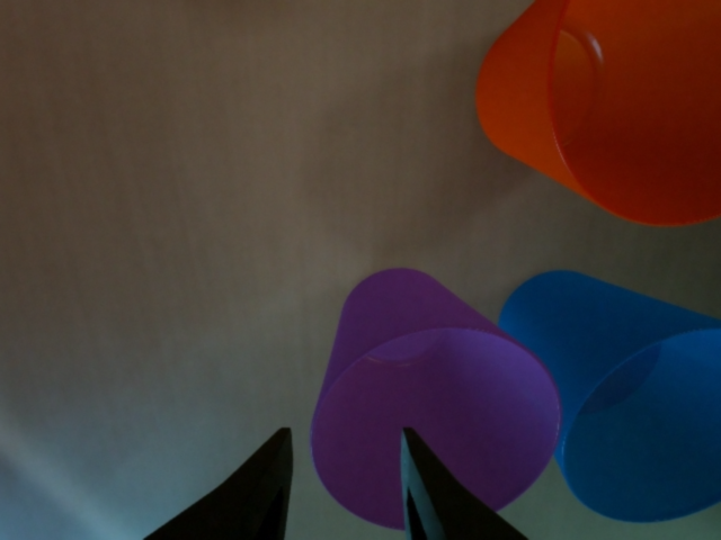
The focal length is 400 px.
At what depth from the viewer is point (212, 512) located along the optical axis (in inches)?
2.71

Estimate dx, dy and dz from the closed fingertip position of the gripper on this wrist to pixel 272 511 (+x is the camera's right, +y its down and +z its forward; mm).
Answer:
(-18, 9, -16)

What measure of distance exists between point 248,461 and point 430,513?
1.60 inches

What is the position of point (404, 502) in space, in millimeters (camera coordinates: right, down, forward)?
(12, 60, 104)

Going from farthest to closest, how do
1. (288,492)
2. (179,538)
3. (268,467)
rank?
1. (288,492)
2. (268,467)
3. (179,538)

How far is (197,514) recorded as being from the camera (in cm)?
6.8

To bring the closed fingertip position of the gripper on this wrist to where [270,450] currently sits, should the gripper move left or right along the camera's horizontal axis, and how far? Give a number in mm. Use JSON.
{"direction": "left", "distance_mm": 17}

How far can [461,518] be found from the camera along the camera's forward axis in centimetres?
6.7

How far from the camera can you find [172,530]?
0.209 feet

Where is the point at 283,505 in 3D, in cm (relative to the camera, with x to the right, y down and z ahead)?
(-1.9, 5.9, 10.0)

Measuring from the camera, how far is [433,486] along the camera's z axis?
0.08 meters

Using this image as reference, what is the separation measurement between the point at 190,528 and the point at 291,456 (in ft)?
0.16

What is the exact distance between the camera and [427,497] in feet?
0.25

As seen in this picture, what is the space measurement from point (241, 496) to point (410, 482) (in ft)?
0.13

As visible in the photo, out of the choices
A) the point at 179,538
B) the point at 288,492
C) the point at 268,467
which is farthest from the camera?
the point at 288,492

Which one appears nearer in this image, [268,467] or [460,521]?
[460,521]

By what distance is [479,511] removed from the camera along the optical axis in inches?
2.72

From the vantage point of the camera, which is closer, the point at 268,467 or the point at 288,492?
the point at 268,467

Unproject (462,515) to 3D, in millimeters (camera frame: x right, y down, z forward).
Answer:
(17, 41, 68)

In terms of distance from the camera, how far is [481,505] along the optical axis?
0.07m

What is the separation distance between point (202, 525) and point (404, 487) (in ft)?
0.19

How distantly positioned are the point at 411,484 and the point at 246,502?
39 mm

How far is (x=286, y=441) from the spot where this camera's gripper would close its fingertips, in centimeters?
1.9

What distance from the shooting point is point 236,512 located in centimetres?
6.9
